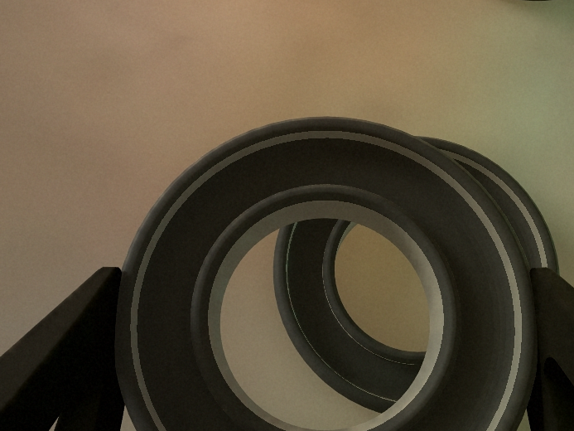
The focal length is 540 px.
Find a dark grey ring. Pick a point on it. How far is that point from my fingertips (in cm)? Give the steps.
Where the fingertips would meet: at (325, 288), depth: about 9.9 cm
Dark grey ring: at (465, 404), depth: about 9.4 cm
Forward = object depth - fingertip depth = 9.4 - 9.9 = -0.5 cm
Right of the fingertips: about 2.4 cm
Down from the fingertips: about 2.0 cm
Total distance = sqrt(forward^2 + right^2 + down^2) = sqrt((-0.5)^2 + 2.4^2 + 2.0^2) = 3.2 cm
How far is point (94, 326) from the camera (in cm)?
8.3
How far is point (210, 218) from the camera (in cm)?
10.3
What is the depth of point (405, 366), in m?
0.14
